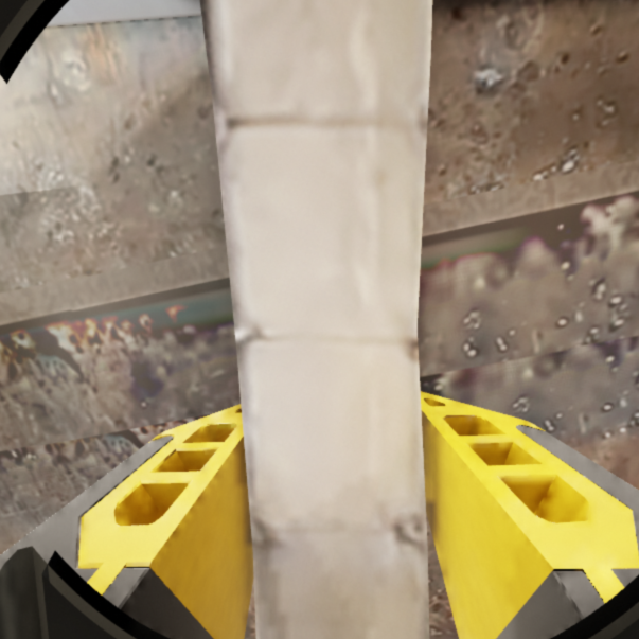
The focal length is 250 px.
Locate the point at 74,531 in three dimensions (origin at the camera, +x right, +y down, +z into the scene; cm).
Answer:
(-4.1, 3.5, 4.3)

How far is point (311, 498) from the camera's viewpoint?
6.7 cm

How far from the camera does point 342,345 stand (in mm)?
63

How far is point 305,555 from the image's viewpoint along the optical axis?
0.068 m

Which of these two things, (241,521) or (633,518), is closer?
(633,518)

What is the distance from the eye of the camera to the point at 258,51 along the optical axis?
5.3cm

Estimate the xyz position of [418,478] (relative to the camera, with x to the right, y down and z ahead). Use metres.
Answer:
(0.026, 0.042, 0.064)

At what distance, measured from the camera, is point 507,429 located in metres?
0.062

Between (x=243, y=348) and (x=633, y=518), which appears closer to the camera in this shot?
(x=633, y=518)

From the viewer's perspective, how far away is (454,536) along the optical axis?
59 millimetres

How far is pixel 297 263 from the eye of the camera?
2.38 inches

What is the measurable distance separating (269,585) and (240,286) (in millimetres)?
82

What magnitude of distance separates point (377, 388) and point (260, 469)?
39mm

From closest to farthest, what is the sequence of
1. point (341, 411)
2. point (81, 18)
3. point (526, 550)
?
point (526, 550)
point (341, 411)
point (81, 18)

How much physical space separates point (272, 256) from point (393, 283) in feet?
0.099

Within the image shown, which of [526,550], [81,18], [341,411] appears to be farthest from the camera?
[81,18]

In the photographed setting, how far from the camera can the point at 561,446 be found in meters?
0.054

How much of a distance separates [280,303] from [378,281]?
2.5 cm

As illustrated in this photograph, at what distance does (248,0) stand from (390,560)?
0.445ft

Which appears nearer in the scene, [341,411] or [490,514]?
[490,514]

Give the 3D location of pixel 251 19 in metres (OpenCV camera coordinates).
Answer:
(-0.014, -0.063, 0.052)

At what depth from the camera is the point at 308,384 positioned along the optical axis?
0.213ft

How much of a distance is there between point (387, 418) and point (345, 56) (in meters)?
0.082
